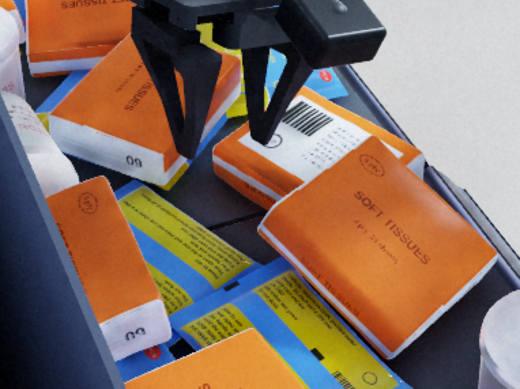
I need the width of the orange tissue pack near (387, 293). 0.109 m
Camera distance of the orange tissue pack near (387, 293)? 0.787 m
